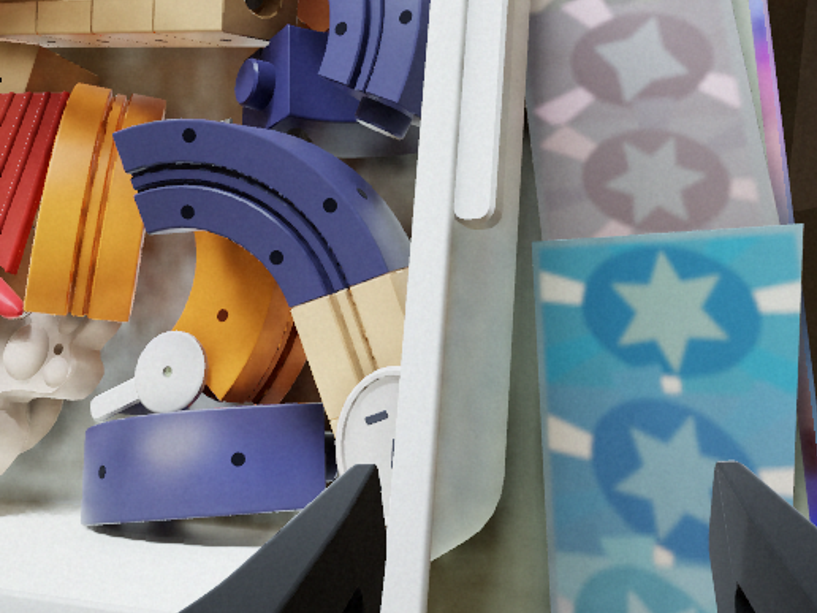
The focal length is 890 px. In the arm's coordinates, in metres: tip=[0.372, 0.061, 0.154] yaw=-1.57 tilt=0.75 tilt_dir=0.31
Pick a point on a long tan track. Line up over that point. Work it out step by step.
Long tan track: pixel (57, 2)
Where the gripper would land: (702, 480)
Error right in the picture ≈ -0.225 m
Error up in the picture ≈ 0.176 m
Picture right, in the arm's axes = (cos(yaw), sin(yaw)) = (cos(-1.57), sin(-1.57)) = (0.001, -1.000)
Picture up, in the arm's axes = (-sin(yaw), cos(yaw)) = (1.000, 0.001)
Move = error right * picture right + error up * picture up = -0.225 * (0.001, -1.000) + 0.176 * (1.000, 0.001) = (0.176, 0.225) m
Target = tip + move = (0.372, 0.061) + (0.176, 0.225) = (0.548, 0.286) m
Distance to move = sqrt(0.176^2 + 0.225^2) = 0.286 m
Lined up to begin with (within 0.02 m)? 0.286 >= 0.02, so no
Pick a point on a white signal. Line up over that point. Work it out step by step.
White signal: pixel (179, 357)
Where the gripper would land: (702, 480)
Error right in the picture ≈ -0.165 m
Error up in the picture ≈ 0.040 m
Picture right, in the arm's axes = (cos(yaw), sin(yaw)) = (cos(-1.57), sin(-1.57)) = (0.001, -1.000)
Picture up, in the arm's axes = (-sin(yaw), cos(yaw)) = (1.000, 0.001)
Move = error right * picture right + error up * picture up = -0.165 * (0.001, -1.000) + 0.040 * (1.000, 0.001) = (0.040, 0.165) m
Target = tip + move = (0.372, 0.061) + (0.040, 0.165) = (0.412, 0.226) m
Distance to move = sqrt(0.040^2 + 0.165^2) = 0.170 m
Lined up to begin with (within 0.02 m)? 0.170 >= 0.02, so no
